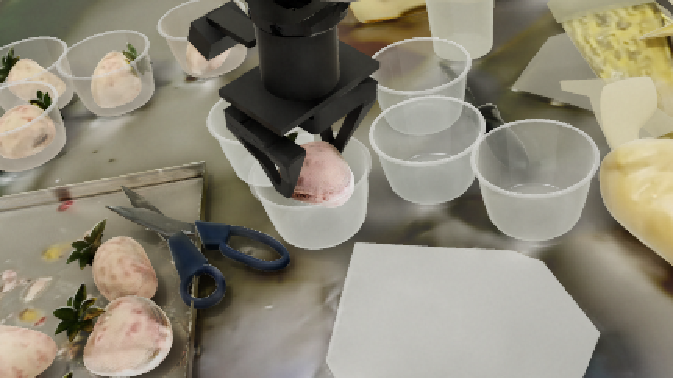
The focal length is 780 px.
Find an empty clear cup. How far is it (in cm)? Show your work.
Position in the image: (411, 156)
Edges: (384, 170), (485, 122)
Size in the image = sqrt((485 - 384)^2 + (170 - 122)^2) = 112 px
Actual size ≈ 9.4 cm
Distance = focal length * actual size / size in the image = 780 * 9.4 / 112 = 65.5 cm
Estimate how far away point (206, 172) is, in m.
0.738
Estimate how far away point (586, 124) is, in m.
0.734
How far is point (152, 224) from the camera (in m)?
0.661
